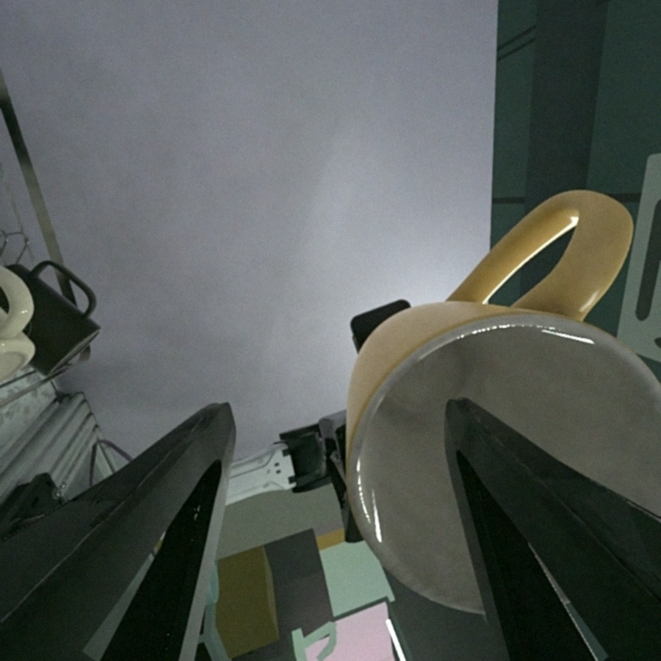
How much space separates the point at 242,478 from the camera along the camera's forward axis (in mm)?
472

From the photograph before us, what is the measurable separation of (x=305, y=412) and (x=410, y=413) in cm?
67.4

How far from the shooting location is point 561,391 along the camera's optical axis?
0.402ft

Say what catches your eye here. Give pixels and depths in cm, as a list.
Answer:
- metal wire dish rack (4, 102): 44.0 cm

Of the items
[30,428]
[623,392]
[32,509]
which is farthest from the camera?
[30,428]

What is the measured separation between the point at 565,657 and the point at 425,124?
79.0cm

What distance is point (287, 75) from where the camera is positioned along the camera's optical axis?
60.0 centimetres

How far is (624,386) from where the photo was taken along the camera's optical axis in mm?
91

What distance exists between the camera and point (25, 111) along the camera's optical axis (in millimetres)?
522

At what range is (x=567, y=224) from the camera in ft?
0.358

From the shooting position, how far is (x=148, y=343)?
679 millimetres

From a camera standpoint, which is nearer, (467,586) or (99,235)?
(467,586)

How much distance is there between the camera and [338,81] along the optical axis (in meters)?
0.623

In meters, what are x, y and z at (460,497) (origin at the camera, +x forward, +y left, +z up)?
(0.088, -0.032, -0.042)

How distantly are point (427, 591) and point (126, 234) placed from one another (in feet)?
2.238

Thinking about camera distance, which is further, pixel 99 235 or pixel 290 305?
pixel 290 305

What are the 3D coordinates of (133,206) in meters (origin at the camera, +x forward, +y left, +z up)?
(0.598, 0.335, 0.212)

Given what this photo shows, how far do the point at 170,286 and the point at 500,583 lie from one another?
0.685 metres
